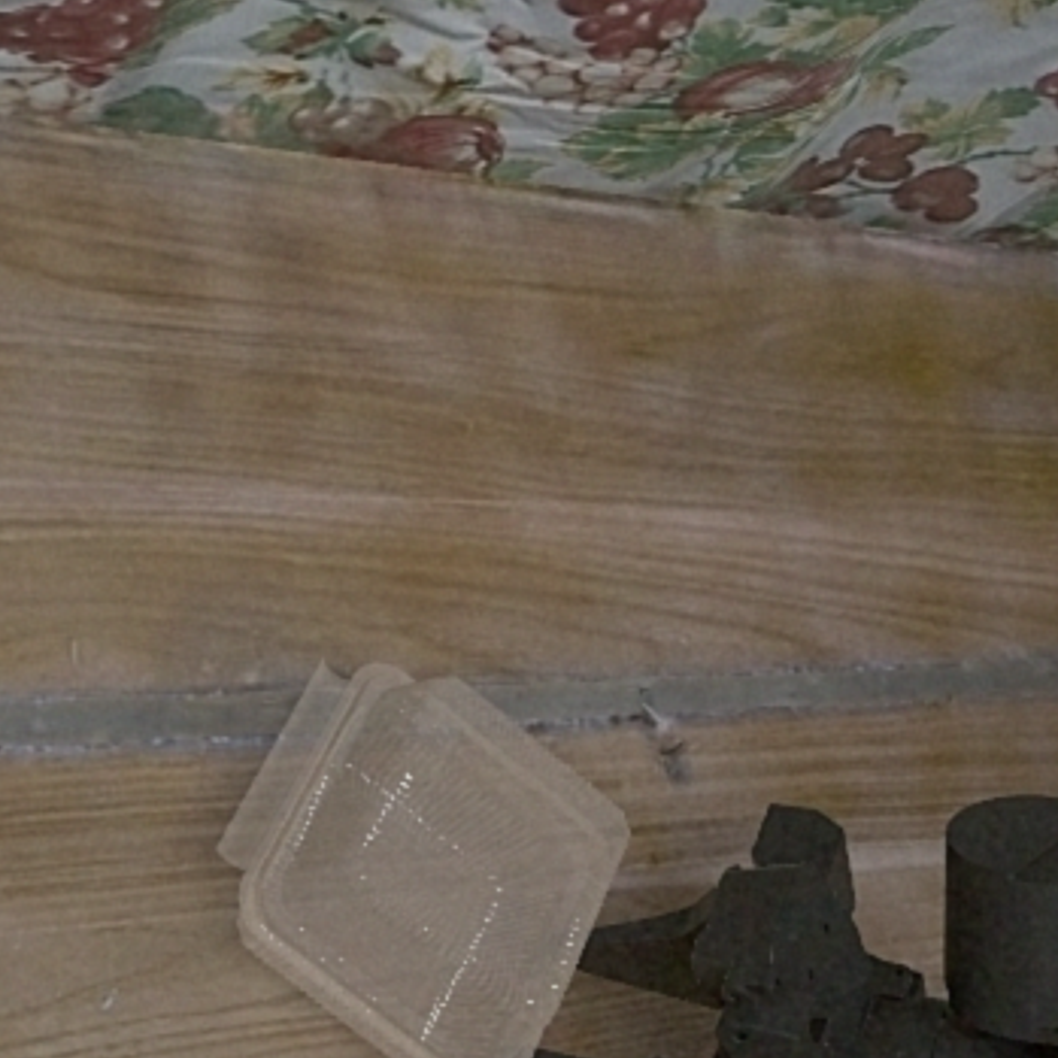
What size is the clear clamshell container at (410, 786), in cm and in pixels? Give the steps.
Actual size: about 13.1 cm
Edge pixels: (257, 775), (578, 956)
Size in pixels = sqrt((578 - 257)^2 + (956 - 775)^2) = 369 px
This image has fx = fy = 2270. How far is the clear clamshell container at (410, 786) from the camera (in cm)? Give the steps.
Distance from the camera = focal length * actual size / size in pixels = 2270 * 13.1 / 369 = 80.6 cm
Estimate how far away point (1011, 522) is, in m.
1.16
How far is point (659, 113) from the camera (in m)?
1.04
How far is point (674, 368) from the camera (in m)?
1.08
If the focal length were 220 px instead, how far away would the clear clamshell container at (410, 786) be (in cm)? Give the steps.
Distance from the camera = focal length * actual size / size in pixels = 220 * 13.1 / 369 = 7.8 cm
